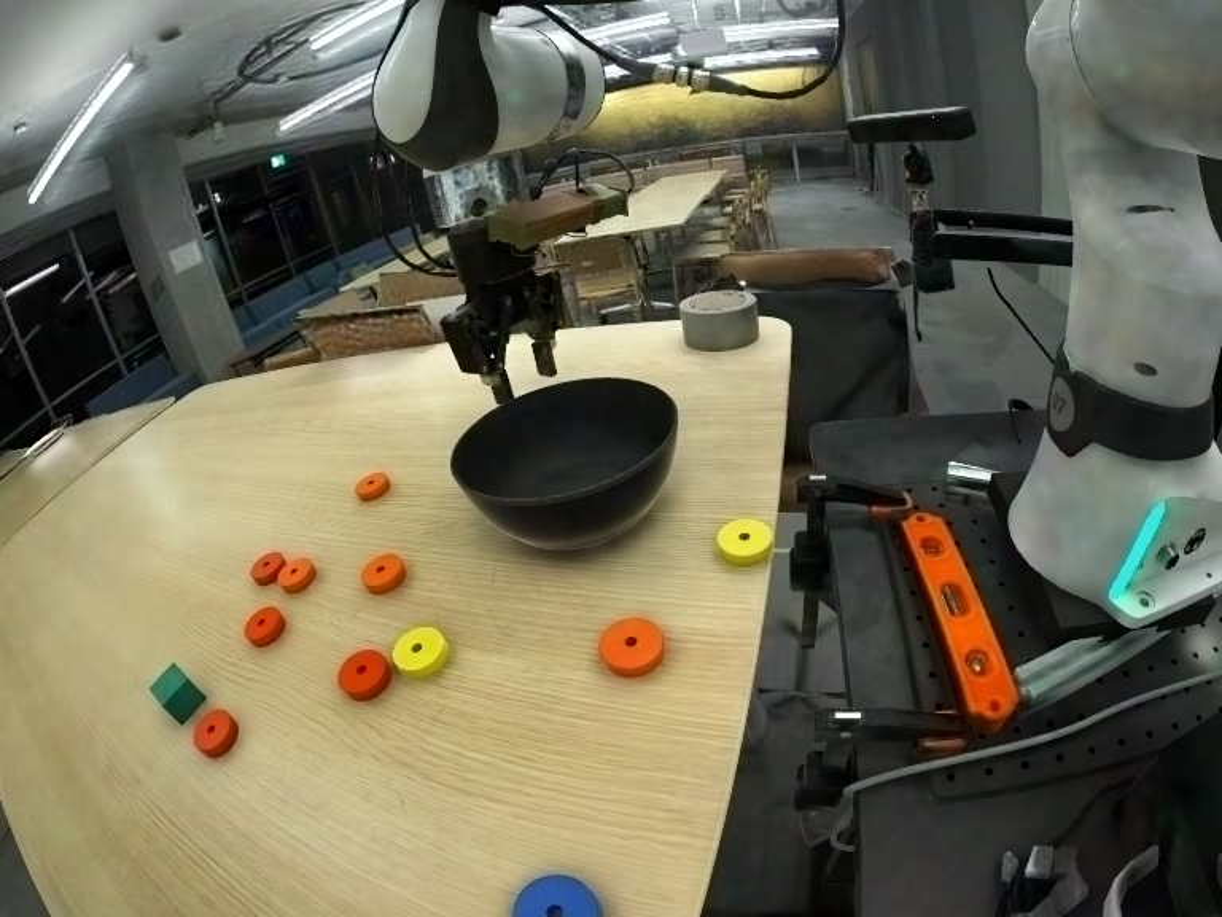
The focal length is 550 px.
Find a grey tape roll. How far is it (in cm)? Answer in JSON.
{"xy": [710, 316], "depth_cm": 61.0}
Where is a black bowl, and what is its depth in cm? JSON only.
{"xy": [614, 456], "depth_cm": 46.7}
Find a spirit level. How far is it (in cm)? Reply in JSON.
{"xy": [987, 709], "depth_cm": 24.9}
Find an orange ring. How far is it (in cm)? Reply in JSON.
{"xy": [622, 659], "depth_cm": 28.4}
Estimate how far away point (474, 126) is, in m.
0.277
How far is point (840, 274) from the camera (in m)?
1.036
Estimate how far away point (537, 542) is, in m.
0.368
